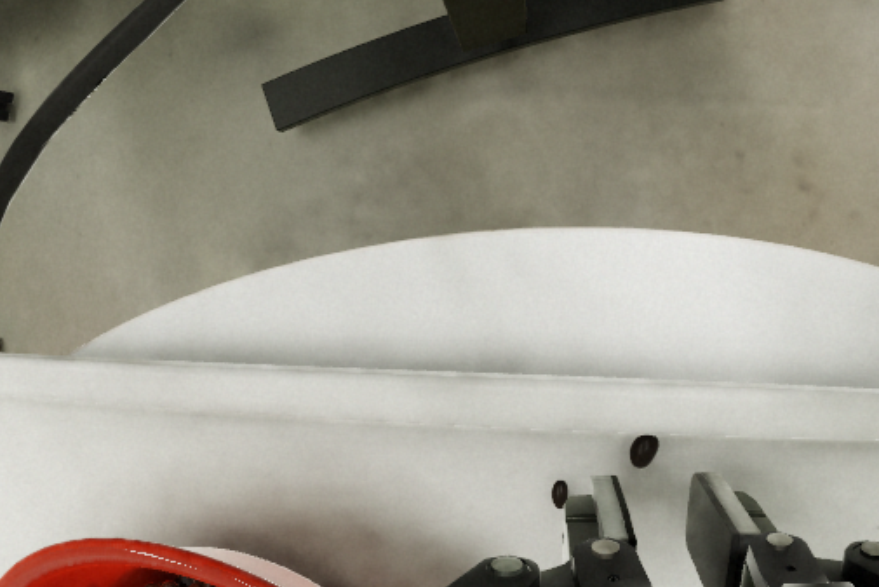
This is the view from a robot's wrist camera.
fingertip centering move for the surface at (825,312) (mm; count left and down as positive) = -54, -48
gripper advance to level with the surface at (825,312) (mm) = 26
